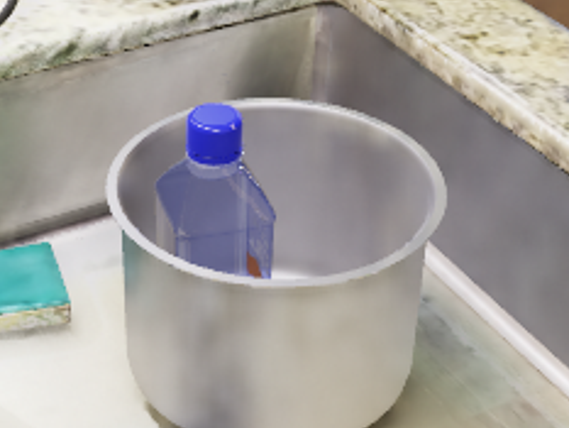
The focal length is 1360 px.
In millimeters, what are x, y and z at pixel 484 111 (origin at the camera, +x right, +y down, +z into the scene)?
(126, -65, 884)

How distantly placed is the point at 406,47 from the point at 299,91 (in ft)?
0.41

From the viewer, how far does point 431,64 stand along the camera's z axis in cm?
90.9

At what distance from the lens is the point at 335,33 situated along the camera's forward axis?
101.1cm

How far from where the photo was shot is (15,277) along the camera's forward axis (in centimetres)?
89.8

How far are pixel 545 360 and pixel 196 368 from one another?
24.3 centimetres

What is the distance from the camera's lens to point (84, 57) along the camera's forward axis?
911 millimetres

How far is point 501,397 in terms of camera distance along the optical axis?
85.7 centimetres

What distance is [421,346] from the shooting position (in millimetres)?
895

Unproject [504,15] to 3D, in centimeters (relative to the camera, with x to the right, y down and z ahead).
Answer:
(14.7, -13.3, 94.2)

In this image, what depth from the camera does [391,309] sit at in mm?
769

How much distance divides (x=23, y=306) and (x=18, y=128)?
12.8 cm

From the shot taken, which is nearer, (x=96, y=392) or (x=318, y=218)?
(x=96, y=392)

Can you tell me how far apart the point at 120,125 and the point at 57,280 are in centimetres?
12.9

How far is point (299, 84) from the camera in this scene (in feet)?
3.37

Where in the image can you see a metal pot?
[343, 289]

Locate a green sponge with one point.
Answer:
[15, 292]
